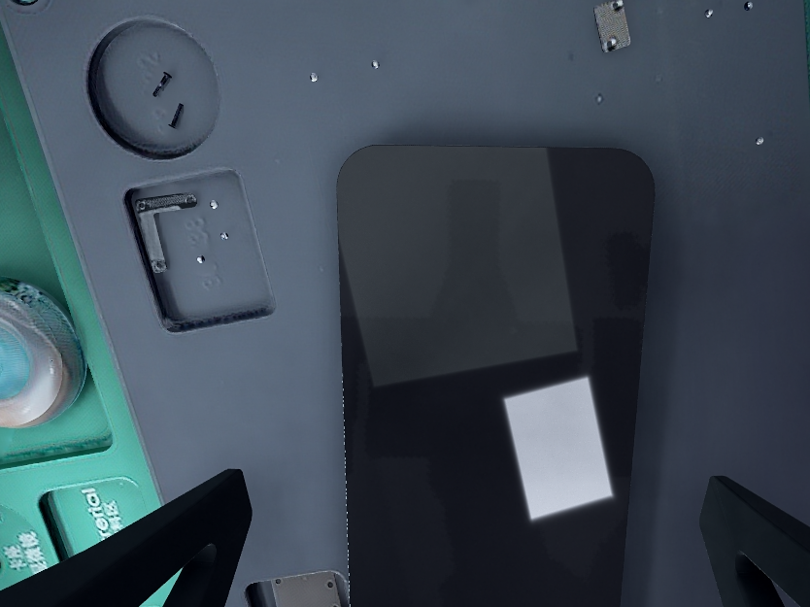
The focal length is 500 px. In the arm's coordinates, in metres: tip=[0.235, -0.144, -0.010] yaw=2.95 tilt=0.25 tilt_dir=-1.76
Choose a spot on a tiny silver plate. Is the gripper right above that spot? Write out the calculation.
Tiny silver plate: at (606, 18)
Spot straight below the gripper: (474, 451)
Gap right in the image ~ 0.030 m
Gap up in the image ~ 0.104 m
Image right, in the arm's axes = (cos(yaw), sin(yaw)) = (cos(2.95), sin(2.95)) = (-0.982, 0.190)
Image up, in the arm's axes = (-sin(yaw), cos(yaw)) = (-0.190, -0.982)
Move = gap right * image right + gap up * image up = 0.030 * (-0.982, 0.190) + 0.104 * (-0.190, -0.982) = (-0.049, -0.096) m
Goal = tip + move = (0.235, -0.144) + (-0.049, -0.096) = (0.186, -0.240) m
Distance to move = sqrt((-0.049)**2 + (-0.096)**2) = 0.108 m
Lined up (within 0.02 m)? 0.108 >= 0.02, so no
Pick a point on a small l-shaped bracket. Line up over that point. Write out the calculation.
Small l-shaped bracket: at (156, 256)
Spot straight below the gripper: (474, 451)
Gap right in the image ~ -0.084 m
Gap up in the image ~ 0.048 m
Image right, in the arm's axes = (cos(yaw), sin(yaw)) = (cos(2.95), sin(2.95)) = (-0.982, 0.190)
Image up, in the arm's axes = (-sin(yaw), cos(yaw)) = (-0.190, -0.982)
Move = gap right * image right + gap up * image up = -0.084 * (-0.982, 0.190) + 0.048 * (-0.190, -0.982) = (0.073, -0.063) m
Goal = tip + move = (0.235, -0.144) + (0.073, -0.063) = (0.308, -0.207) m
Distance to move = sqrt(0.073**2 + (-0.063)**2) = 0.096 m
Lined up before the move (within 0.02 m)? 0.096 >= 0.02, so no
